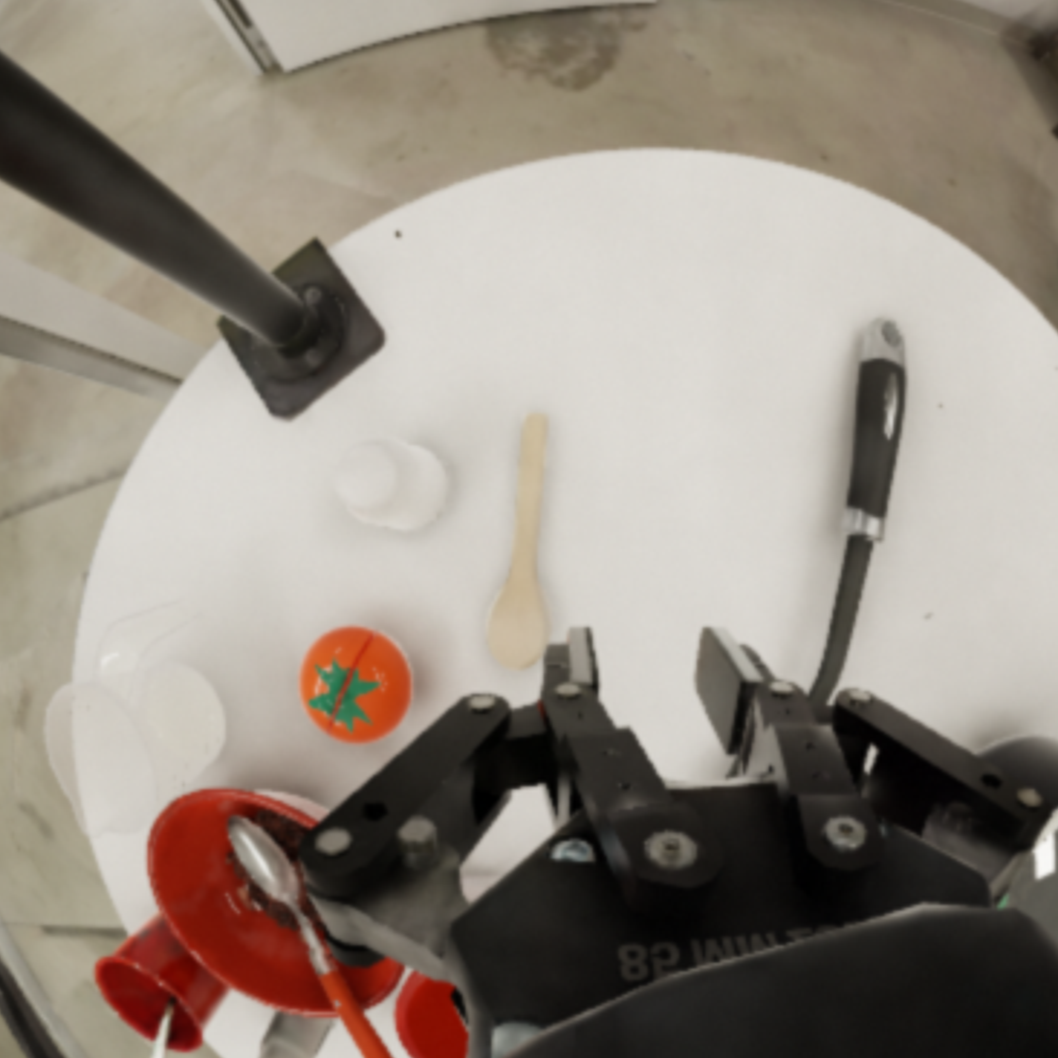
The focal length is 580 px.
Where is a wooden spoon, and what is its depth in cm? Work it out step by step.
Location: (518, 643)
Edges: (518, 460), (518, 669)
Size in pixels = 669 - 460 = 209 px
Real size: about 10.6 cm
Distance = focal length * real size / size in pixels = 580 * 10.6 / 209 = 29.4 cm
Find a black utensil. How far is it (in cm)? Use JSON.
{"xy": [880, 377], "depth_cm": 25.7}
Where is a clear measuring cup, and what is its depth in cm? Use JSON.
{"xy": [96, 750], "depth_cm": 25.9}
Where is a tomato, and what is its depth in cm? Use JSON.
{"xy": [313, 689], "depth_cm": 25.7}
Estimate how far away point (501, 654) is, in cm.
29.3
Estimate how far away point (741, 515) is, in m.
0.288
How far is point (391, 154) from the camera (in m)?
0.970
